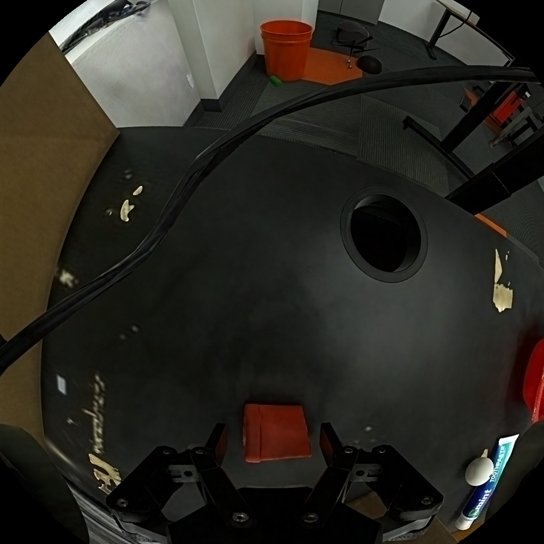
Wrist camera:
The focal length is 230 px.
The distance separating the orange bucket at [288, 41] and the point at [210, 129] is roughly 128.5 cm.
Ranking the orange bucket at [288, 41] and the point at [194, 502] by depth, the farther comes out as the orange bucket at [288, 41].
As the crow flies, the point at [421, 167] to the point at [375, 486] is 141.6 cm.
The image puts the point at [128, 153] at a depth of 18.8 cm.
